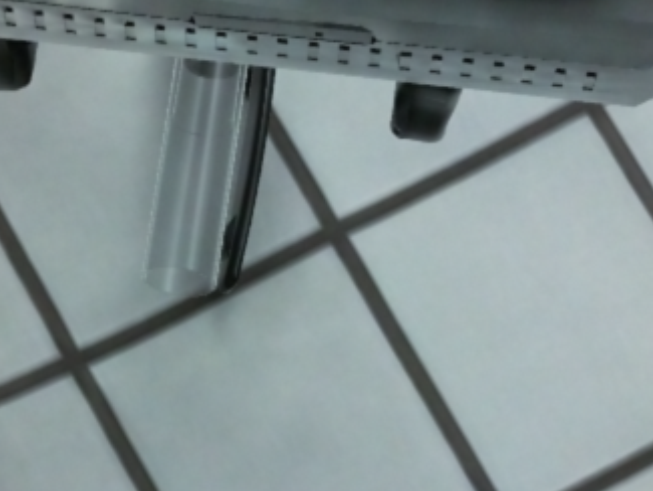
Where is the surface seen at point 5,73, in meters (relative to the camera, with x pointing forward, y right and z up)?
(0.581, -0.040, 0.022)

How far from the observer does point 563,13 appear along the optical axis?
0.446 meters

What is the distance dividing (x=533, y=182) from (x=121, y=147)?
0.181 ft

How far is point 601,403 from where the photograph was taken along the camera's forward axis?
60.7 centimetres

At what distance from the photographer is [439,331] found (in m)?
0.611

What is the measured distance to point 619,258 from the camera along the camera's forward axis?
615 millimetres

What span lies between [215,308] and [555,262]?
4.5 centimetres

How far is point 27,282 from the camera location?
0.611 meters

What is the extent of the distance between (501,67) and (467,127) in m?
0.166

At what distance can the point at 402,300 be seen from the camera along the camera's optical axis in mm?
612

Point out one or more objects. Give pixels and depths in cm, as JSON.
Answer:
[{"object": "clear pen cap", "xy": [189, 222], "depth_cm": 60.4}]

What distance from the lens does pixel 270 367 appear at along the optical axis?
23.95 inches

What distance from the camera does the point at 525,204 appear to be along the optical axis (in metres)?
0.617

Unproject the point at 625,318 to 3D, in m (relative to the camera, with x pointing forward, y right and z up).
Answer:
(0.611, 0.039, -0.010)

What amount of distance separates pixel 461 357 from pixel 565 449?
0.019 m
